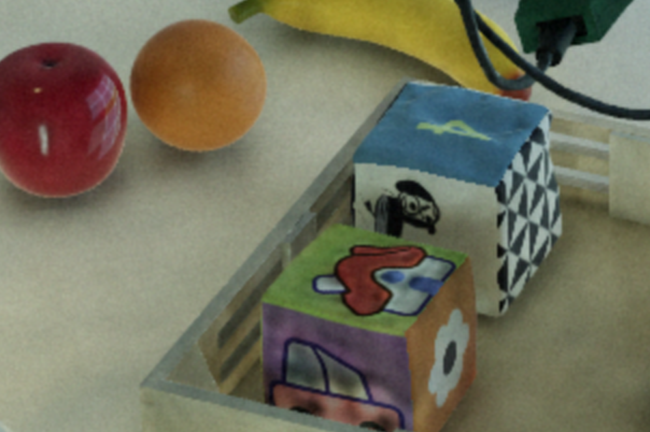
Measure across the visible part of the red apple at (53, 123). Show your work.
Actual size ≈ 8.0 cm
Endpoints: (53, 42), (53, 197)
Size in pixels = 197 - 42 = 155 px
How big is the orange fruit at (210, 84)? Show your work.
Actual size ≈ 7.2 cm
Endpoints: (129, 84), (266, 84)
Size in pixels = 266 - 129 = 137 px
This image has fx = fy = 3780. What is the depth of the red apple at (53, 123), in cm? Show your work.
Depth = focal length * actual size / size in pixels = 3780 * 8.0 / 155 = 195.1 cm
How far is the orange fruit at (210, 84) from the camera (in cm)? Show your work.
Depth = focal length * actual size / size in pixels = 3780 * 7.2 / 137 = 198.7 cm
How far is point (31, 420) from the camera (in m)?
1.810
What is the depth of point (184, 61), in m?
1.975
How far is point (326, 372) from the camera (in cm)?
175.7
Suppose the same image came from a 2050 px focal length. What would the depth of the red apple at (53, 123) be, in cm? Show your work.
Depth = focal length * actual size / size in pixels = 2050 * 8.0 / 155 = 105.8 cm
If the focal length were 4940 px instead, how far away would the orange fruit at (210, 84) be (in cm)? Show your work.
Depth = focal length * actual size / size in pixels = 4940 * 7.2 / 137 = 259.6 cm
